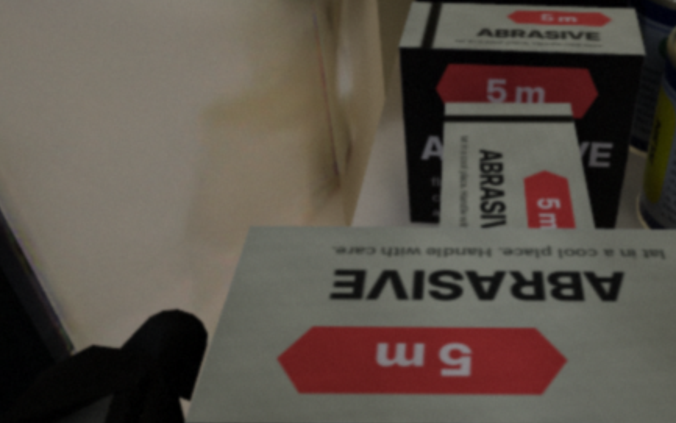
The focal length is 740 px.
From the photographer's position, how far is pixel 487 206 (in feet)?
0.64

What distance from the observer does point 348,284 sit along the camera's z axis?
11.4 centimetres

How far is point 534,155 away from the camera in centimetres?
21.0

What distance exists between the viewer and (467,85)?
0.28m

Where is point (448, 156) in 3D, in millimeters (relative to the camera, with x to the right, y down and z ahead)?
(33, -16, 214)

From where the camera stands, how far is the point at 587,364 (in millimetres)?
96

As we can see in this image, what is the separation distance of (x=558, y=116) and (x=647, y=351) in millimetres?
141

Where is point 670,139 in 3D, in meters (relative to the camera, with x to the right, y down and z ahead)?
(0.127, -0.028, 0.269)

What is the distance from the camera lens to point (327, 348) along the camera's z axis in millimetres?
104

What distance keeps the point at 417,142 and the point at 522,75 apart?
0.05 metres

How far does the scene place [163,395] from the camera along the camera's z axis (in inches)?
4.12

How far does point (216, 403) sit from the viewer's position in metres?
0.10

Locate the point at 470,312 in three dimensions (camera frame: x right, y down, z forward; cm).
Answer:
(2.0, 1.5, 10.6)

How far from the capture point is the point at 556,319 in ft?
0.34

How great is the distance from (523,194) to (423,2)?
13.3 centimetres
